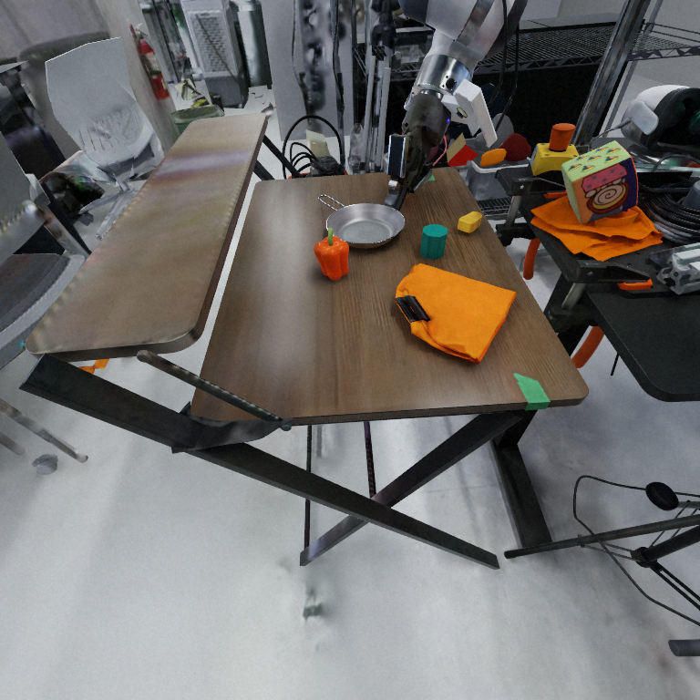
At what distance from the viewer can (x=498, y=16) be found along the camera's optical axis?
0.488 metres

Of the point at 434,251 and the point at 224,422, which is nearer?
the point at 224,422

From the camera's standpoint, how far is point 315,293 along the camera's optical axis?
543 mm

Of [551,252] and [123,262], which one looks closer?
[123,262]

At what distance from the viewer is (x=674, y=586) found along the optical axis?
0.747 m

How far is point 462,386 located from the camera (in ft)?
1.371

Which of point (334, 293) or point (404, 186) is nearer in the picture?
point (334, 293)

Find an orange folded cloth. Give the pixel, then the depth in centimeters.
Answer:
(474, 321), 46.3 centimeters

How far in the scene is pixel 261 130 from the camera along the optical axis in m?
0.650

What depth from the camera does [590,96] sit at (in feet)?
2.356

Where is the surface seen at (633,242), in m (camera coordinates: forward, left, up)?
(0.556, -0.433, 0.163)

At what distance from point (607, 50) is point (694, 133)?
22.4 cm

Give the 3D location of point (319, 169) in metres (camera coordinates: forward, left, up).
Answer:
(1.840, 0.154, 0.908)

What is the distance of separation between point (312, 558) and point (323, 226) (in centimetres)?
74.9

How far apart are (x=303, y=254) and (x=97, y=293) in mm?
324

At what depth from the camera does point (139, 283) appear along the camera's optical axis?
36.3cm

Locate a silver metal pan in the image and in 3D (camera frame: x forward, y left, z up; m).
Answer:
(379, 227), at (0.659, -0.054, 0.222)

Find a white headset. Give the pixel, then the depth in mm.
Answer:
[665,117], 602 mm

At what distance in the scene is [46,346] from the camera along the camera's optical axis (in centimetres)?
31.2

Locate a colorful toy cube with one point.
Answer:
(595, 199)

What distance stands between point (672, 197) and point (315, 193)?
2.045 feet
